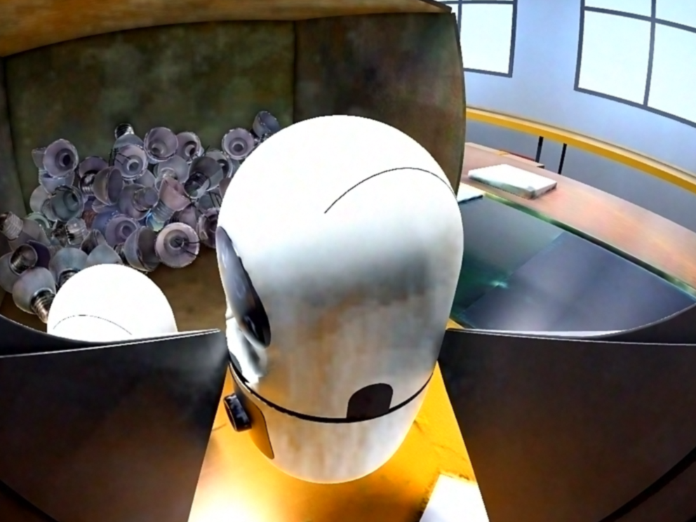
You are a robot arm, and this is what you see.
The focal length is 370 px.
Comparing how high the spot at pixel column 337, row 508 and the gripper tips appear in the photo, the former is lower.
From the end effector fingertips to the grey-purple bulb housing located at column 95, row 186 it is 0.386 m.
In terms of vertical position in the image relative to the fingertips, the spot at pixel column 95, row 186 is further up.
